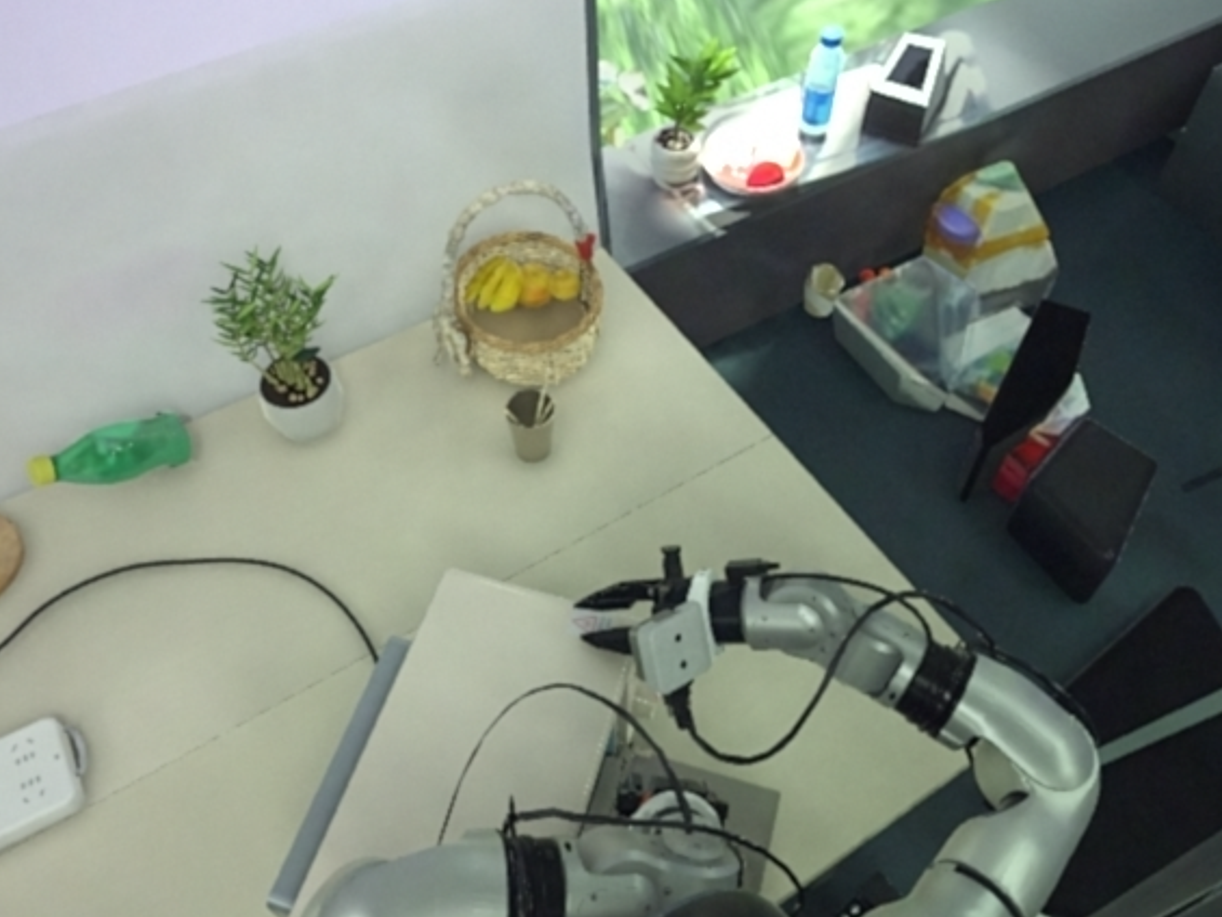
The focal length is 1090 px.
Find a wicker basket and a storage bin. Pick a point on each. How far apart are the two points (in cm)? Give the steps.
Wicker basket: pixel (502, 344), depth: about 116.0 cm
Storage bin: pixel (909, 364), depth: about 213.1 cm
Offset across the image: about 68.8 cm
Depth offset = 213.1 - 116.0 = 97.1 cm
Distance = sqrt(offset across the image^2 + depth offset^2) = sqrt(68.8^2 + 97.1^2) = 119.0 cm
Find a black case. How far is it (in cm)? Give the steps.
Pixel: (1080, 513)
Edges: (1041, 568), (1126, 441)
Span in the image = sqrt((1126 - 1041)^2 + (568 - 441)^2) = 153 px
Real span: about 26.9 cm
Depth = focal length * real span / span in the image = 1090 * 26.9 / 153 = 191.6 cm
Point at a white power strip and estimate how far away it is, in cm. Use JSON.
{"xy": [42, 766], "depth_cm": 96.9}
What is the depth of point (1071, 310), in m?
2.107
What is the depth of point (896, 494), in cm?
208.5
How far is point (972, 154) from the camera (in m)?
2.328
